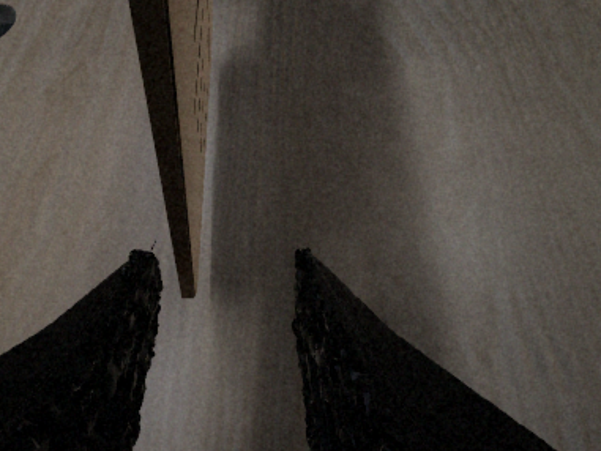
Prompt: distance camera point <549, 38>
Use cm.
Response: 21.6 cm

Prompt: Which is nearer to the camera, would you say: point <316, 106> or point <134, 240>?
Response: point <134, 240>

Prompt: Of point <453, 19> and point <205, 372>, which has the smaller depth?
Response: point <205, 372>

